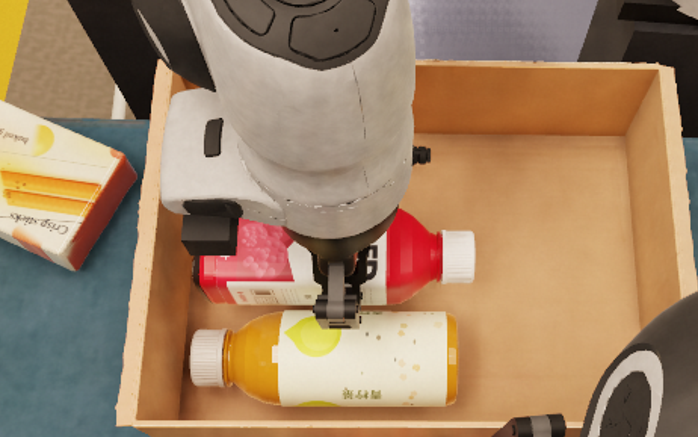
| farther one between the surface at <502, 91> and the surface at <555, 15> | the surface at <555, 15> |
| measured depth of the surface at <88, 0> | 85.0 cm |
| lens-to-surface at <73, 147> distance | 73.2 cm |
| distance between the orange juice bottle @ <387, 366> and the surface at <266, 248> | 11.4 cm |
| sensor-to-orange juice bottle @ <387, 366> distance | 62.9 cm |
